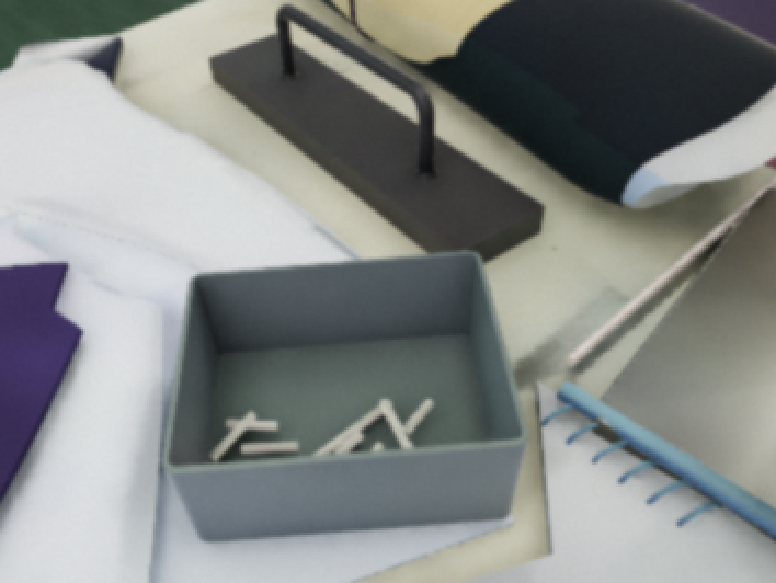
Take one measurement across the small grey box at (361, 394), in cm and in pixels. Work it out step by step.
Real span ≈ 11.4 cm
Opposite edges: (169, 410), (515, 383)
Span in pixels = √((515 - 169)² + (410 - 383)²) = 347 px
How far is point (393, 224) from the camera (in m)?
0.353
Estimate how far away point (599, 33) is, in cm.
34.1
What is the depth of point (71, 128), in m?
0.412
